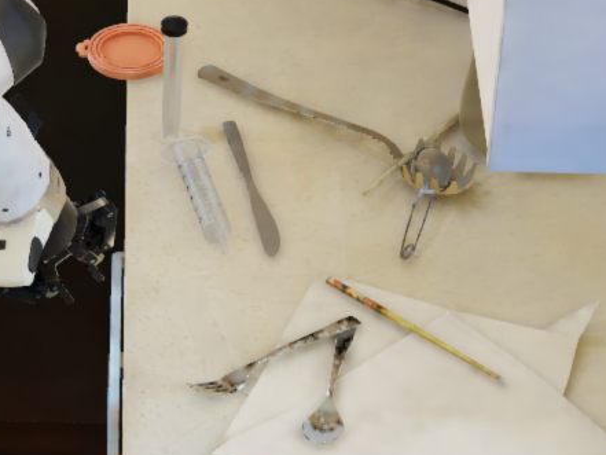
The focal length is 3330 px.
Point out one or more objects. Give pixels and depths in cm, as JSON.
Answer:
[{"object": "pasta server", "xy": [250, 92], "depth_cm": 353.2}, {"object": "paper sheet", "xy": [419, 417], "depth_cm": 310.1}, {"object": "silver fork", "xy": [237, 378], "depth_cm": 317.6}]

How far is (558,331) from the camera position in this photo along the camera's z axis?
127.70 inches

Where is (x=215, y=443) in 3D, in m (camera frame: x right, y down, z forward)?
(-0.082, 0.201, 3.111)

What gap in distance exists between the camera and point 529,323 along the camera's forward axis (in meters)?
3.27

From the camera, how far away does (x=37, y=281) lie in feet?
10.20

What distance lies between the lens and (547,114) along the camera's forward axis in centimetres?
260.9

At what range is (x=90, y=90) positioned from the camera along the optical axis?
3.96m

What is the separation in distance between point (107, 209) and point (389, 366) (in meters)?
0.33

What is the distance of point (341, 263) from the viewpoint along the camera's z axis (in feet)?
10.92

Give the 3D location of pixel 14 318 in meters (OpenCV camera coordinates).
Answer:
(-0.362, 0.114, 4.173)

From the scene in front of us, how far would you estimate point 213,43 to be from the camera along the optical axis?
361.4 cm

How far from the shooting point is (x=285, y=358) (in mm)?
3208

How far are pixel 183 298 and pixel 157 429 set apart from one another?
0.19 m
